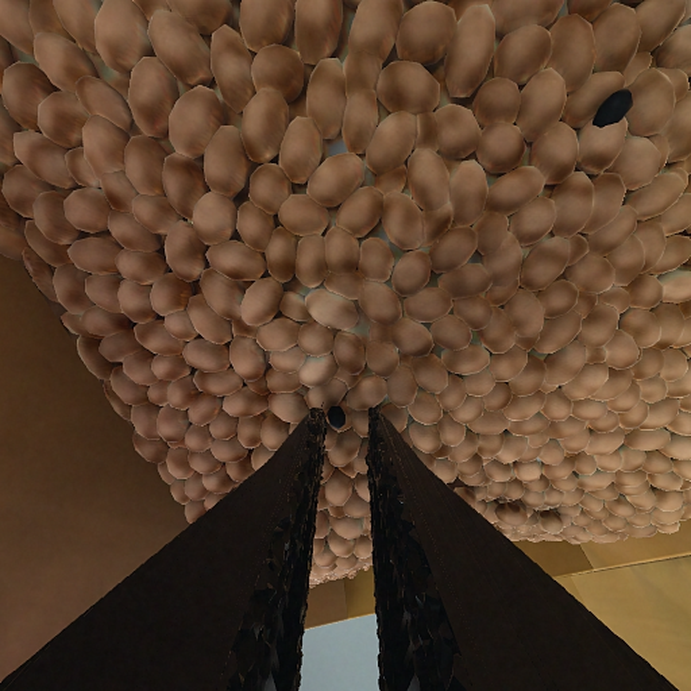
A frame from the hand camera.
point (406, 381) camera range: 0.10 metres
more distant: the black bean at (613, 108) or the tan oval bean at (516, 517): the tan oval bean
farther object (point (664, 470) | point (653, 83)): point (664, 470)
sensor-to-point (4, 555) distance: 0.07 metres
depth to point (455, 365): 0.10 metres
